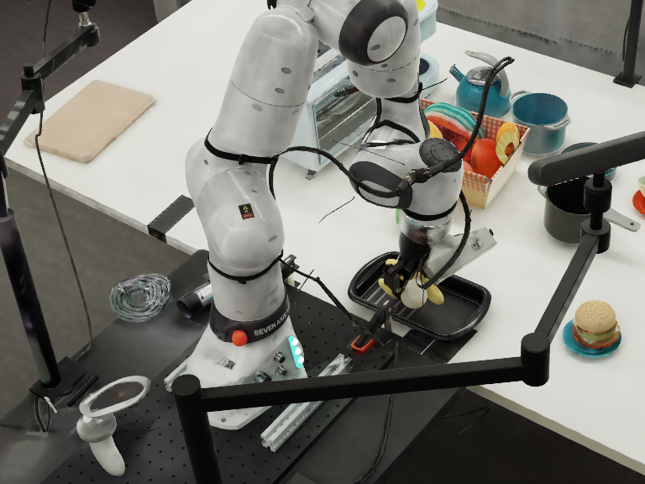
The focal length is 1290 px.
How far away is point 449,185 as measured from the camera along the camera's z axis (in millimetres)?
2018

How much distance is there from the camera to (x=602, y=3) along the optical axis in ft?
10.673

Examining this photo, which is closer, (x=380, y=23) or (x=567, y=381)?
(x=380, y=23)

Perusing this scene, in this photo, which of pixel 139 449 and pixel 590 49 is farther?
pixel 590 49

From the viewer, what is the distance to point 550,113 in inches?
104.88

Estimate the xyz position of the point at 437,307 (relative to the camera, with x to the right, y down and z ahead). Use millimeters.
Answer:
(207, 118, 2315)

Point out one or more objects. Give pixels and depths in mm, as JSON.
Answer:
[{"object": "flat rectangular board", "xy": [122, 105], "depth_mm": 2884}, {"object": "toy hamburger", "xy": [587, 330], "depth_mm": 2176}, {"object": "teal pot", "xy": [533, 107], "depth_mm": 2663}]

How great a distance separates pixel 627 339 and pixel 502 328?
0.213m

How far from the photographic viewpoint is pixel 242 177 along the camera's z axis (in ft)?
5.996

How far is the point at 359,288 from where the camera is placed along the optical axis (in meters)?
2.347

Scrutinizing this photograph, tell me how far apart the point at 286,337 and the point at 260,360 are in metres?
0.055

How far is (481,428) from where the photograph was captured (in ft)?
10.126

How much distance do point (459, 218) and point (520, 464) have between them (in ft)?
2.541

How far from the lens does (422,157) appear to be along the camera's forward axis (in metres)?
2.005

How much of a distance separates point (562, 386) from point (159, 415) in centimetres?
66.8

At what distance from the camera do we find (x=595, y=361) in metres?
2.186

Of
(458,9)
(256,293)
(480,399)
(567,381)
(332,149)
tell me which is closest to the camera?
(256,293)

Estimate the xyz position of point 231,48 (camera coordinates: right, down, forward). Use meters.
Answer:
(-0.215, -0.458, 3.036)
